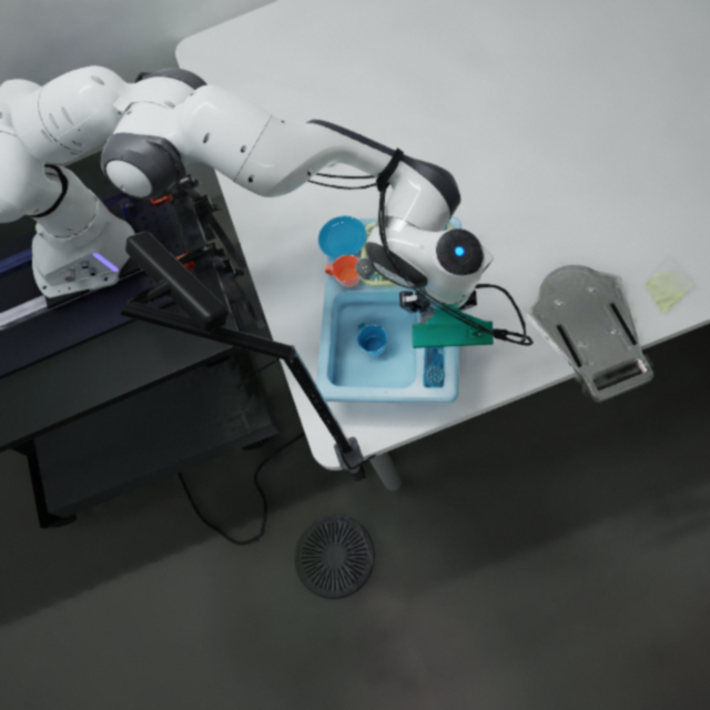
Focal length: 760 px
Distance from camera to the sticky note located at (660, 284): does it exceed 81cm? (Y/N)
Y
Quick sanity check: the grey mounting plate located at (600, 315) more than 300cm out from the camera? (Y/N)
N
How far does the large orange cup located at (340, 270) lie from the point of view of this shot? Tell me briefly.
Approximately 151cm.
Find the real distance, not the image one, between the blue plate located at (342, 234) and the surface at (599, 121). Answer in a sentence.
My estimate is 64cm.
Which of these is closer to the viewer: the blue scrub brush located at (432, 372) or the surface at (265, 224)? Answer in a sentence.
That would be the blue scrub brush located at (432, 372).
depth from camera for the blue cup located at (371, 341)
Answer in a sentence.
That's 152cm.
